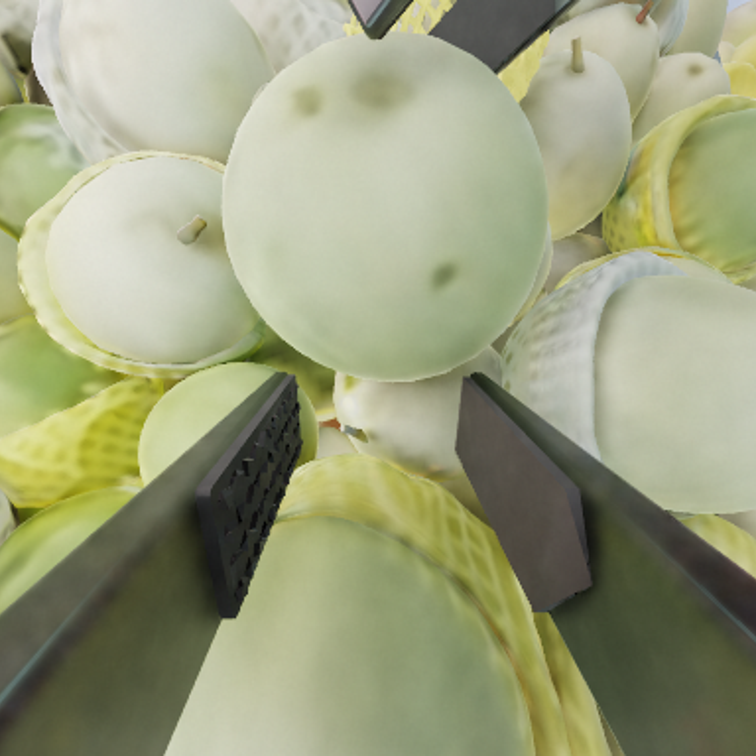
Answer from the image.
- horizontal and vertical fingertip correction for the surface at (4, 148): left by 17 centimeters, up by 10 centimeters
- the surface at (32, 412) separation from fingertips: 15 centimeters
